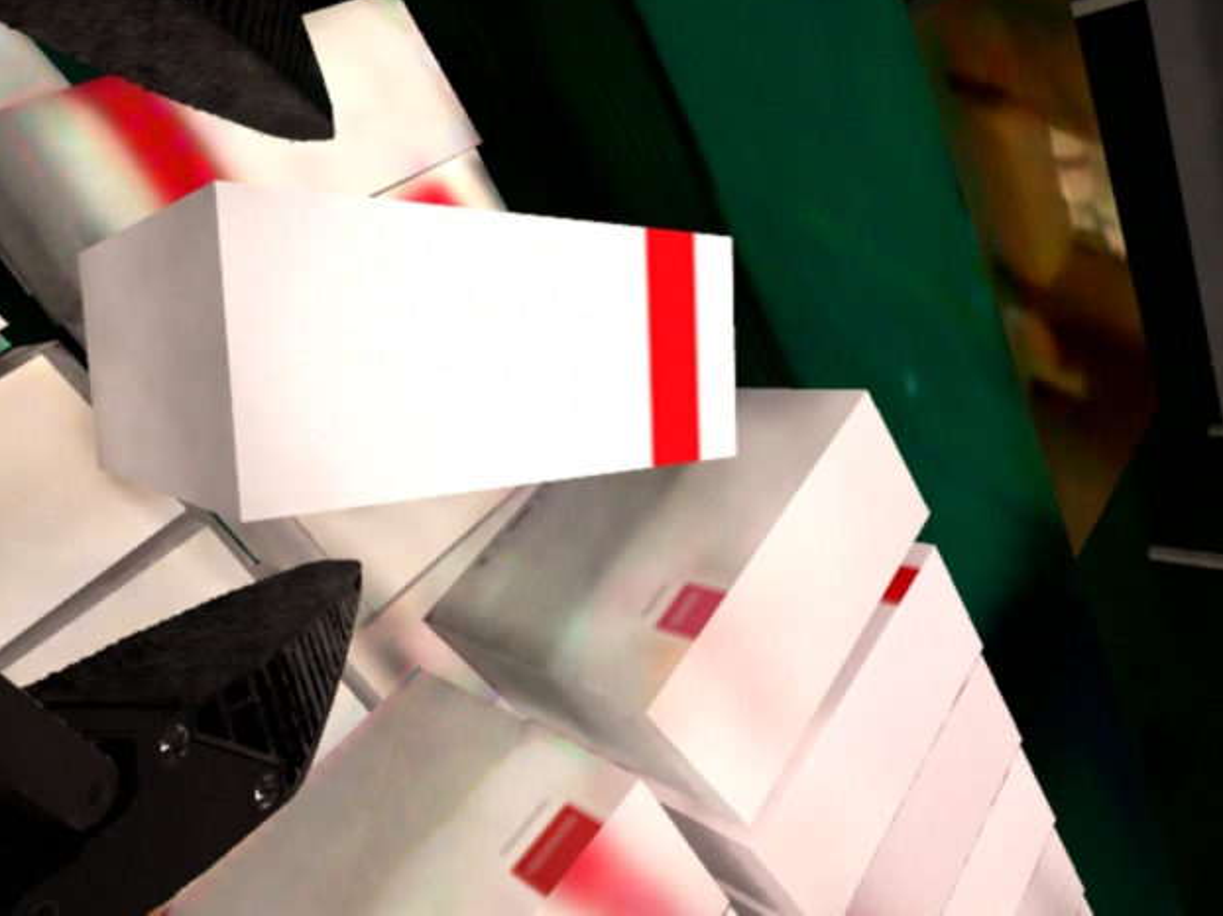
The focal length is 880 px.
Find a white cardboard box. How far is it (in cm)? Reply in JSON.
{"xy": [606, 364], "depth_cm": 21.9}
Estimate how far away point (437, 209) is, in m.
0.186
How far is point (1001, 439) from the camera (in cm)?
117.9
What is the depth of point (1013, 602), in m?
1.227
